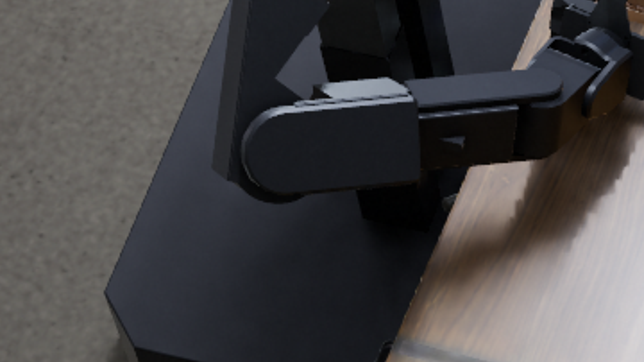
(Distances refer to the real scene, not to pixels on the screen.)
The vector from the spot at pixel 263,301 to the spot at pixel 569,2 has a length of 0.8 m.
The z-distance from the camera to the spot at pixel 584,94 is 3.7 m.
The spot at pixel 124,282 lies at roughly 4.5 m from the camera.
